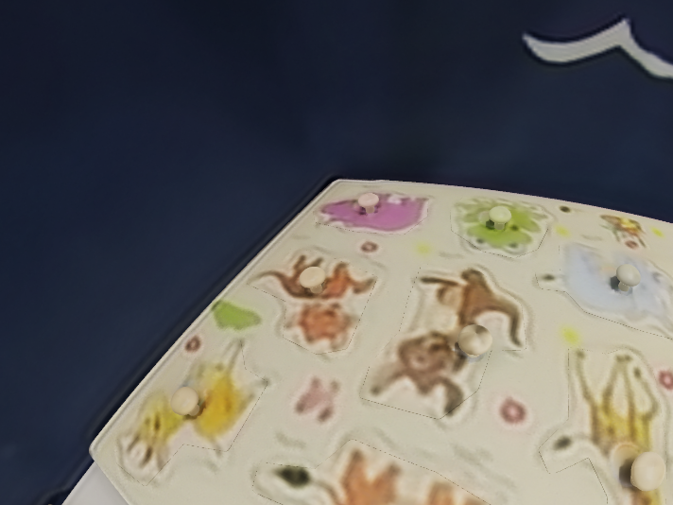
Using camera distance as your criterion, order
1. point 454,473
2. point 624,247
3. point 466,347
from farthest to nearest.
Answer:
point 624,247
point 466,347
point 454,473

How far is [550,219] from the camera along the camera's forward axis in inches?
6.20

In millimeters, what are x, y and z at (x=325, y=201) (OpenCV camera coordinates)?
(-7, -32, 220)

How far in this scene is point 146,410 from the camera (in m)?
0.117

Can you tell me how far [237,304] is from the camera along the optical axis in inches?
6.24

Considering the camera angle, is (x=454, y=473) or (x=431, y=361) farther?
(x=431, y=361)

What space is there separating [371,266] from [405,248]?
2.0cm

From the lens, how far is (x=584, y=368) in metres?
0.092

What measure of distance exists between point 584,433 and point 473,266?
0.278ft

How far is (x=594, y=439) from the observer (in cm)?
7.2

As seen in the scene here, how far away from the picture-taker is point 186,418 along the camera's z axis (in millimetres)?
111

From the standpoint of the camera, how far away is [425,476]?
3.16 inches

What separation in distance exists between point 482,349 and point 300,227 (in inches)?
5.08

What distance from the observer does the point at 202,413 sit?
0.112 meters

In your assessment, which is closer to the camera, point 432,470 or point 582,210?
point 432,470

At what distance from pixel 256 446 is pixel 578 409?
10.5cm

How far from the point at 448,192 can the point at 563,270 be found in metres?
0.088

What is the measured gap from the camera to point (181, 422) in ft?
0.362

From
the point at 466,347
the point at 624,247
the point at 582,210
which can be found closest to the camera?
the point at 466,347

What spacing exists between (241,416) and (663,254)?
8.02 inches

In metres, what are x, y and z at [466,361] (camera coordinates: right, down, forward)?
(0.044, 0.036, 0.108)

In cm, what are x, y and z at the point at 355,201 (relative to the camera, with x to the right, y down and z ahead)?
(1.2, -3.1, 21.1)

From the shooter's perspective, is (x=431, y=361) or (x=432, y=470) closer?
(x=432, y=470)
